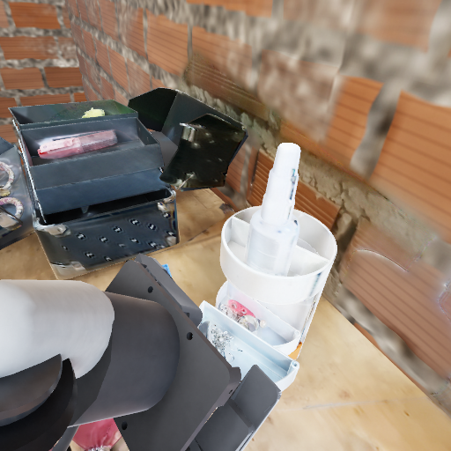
Prompt: is the long pink bar near (84, 144) thinner than 4.4 centimetres across
Reply YES or NO.
Response: YES

Prompt: I need to know which is nearer the camera, the white bottle near (277, 234) or the long pink bar near (84, 144).
Response: the white bottle

Prompt: From where this photo was taken, how far away is the black jewellery case?
Response: about 52.2 centimetres

